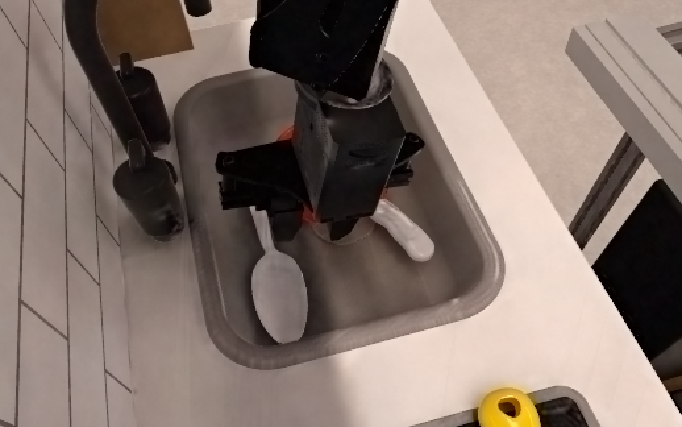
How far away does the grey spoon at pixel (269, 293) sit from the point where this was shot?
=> 14.1 inches
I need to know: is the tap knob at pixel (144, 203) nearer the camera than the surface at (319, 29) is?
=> no
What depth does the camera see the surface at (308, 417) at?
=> 10.5 inches
